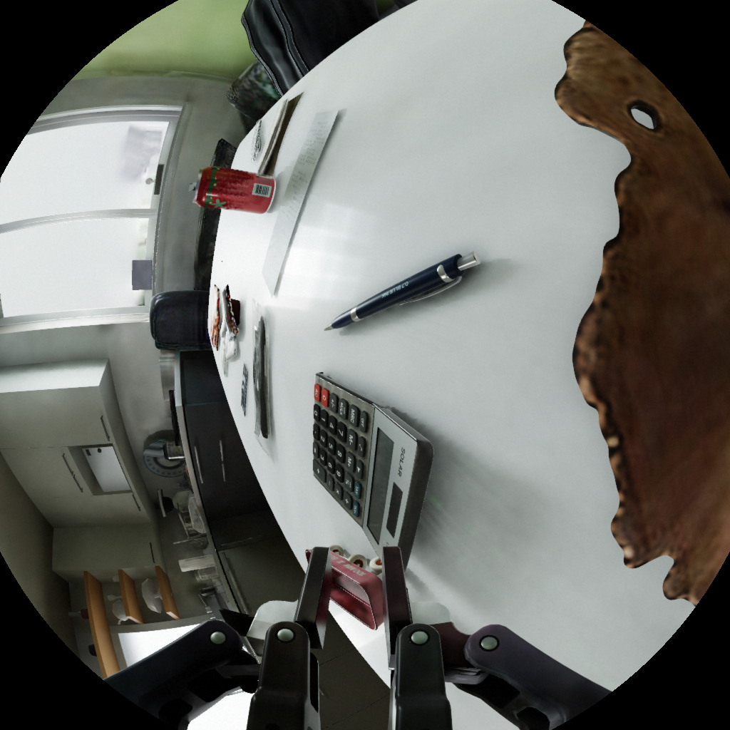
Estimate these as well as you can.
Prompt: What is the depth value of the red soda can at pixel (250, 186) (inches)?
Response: About 12.9 inches.

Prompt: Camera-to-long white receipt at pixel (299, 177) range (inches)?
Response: About 11.2 inches.

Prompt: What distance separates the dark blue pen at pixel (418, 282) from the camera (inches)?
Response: About 5.7 inches.

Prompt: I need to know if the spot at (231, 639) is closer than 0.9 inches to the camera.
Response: Nope.

